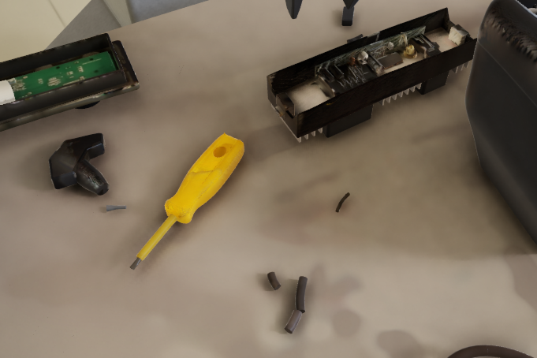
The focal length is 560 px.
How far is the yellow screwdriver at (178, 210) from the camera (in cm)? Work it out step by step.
Actual size ≈ 11.2 cm
Edges: (132, 269), (236, 138)
Size in the image = √((236 − 132)² + (269 − 138)²) = 167 px
Depth = focal length × actual size ÷ size in the image = 560 × 11.2 ÷ 167 = 37.6 cm
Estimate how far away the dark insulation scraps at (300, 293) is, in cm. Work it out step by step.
Actual size ≈ 2.1 cm
Edges: (299, 310), (302, 276)
Size in the image = √((302 − 299)² + (310 − 276)²) = 34 px
Depth = focal length × actual size ÷ size in the image = 560 × 2.1 ÷ 34 = 34.6 cm
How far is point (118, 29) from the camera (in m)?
0.503
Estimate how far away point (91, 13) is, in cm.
105.0
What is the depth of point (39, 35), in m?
1.708
